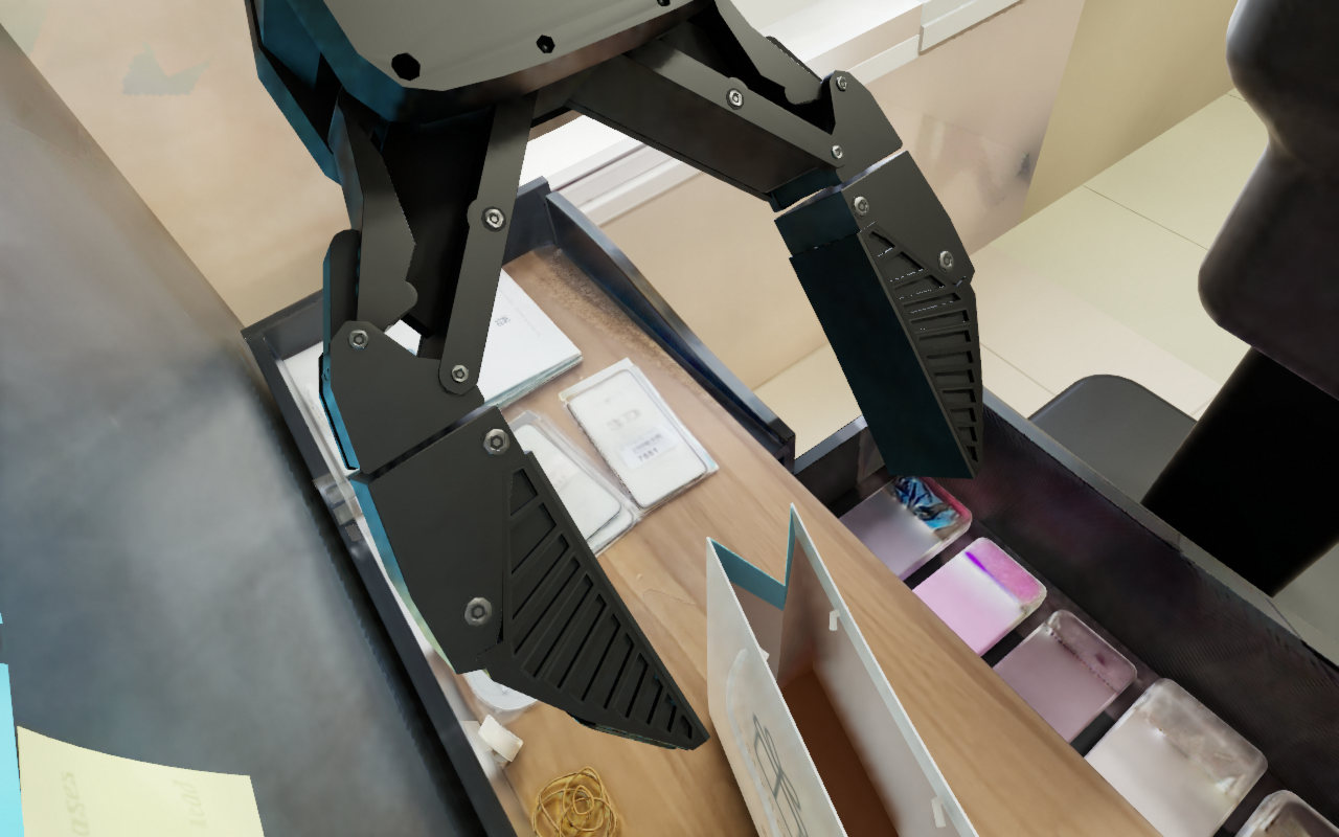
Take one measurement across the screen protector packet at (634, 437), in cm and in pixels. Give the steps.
True size ≈ 6.7 cm
Opposite edges: (606, 457), (665, 415)
Size in the image = √((665 − 606)² + (457 − 415)²) = 72 px
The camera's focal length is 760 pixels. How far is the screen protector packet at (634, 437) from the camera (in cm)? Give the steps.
Distance = focal length × true size ÷ size in the image = 760 × 6.7 ÷ 72 = 70.7 cm
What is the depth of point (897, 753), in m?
0.360
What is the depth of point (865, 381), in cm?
19.1
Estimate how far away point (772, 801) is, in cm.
39.5
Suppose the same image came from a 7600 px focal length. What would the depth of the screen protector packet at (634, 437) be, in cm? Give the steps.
Distance = focal length × true size ÷ size in the image = 7600 × 6.7 ÷ 72 = 707.2 cm
